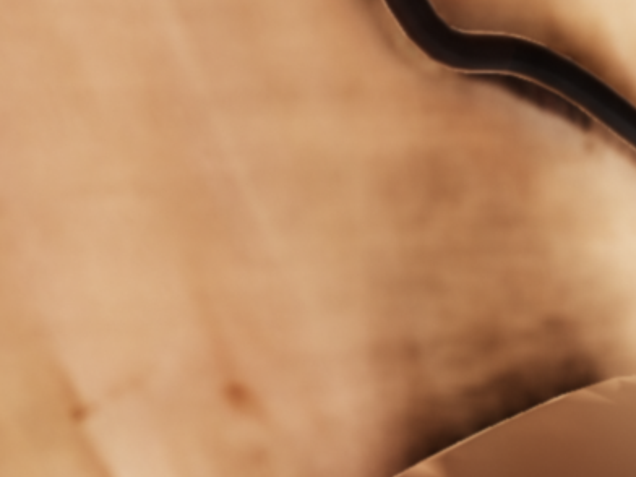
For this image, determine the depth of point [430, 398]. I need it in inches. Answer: 5.7 inches from the camera.
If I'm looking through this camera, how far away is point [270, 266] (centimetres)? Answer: Its depth is about 13.3 centimetres.
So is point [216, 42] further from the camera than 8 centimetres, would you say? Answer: Yes
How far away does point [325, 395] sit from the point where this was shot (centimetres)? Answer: Roughly 13.9 centimetres.
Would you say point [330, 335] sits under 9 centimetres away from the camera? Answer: No
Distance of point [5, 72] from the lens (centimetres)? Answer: Roughly 11.8 centimetres from the viewpoint.
